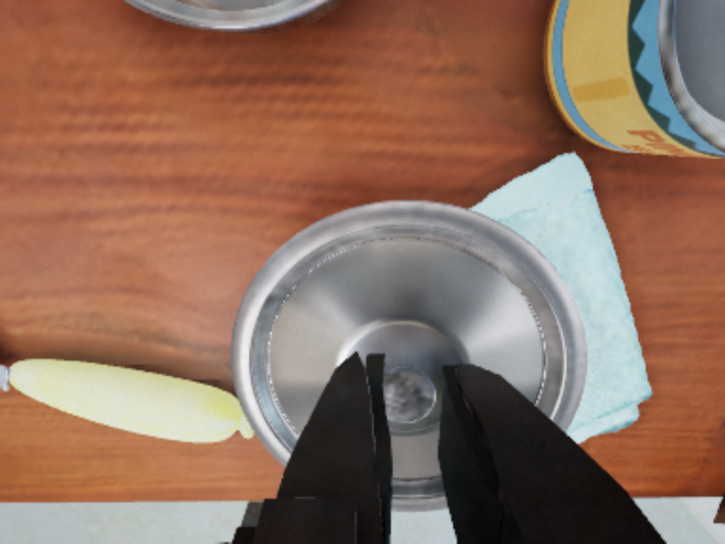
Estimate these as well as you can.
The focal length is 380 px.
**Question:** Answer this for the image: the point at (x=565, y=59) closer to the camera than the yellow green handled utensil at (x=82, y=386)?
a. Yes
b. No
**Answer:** a

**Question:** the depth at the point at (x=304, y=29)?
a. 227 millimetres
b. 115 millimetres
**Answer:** b

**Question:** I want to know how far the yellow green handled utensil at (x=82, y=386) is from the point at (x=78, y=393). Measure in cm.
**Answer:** 0.3 centimetres

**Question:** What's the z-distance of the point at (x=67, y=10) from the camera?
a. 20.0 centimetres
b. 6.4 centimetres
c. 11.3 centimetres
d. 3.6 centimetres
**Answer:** c

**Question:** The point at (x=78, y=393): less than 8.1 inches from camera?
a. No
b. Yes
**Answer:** b

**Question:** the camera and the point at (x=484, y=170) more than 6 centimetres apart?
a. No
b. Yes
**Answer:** b

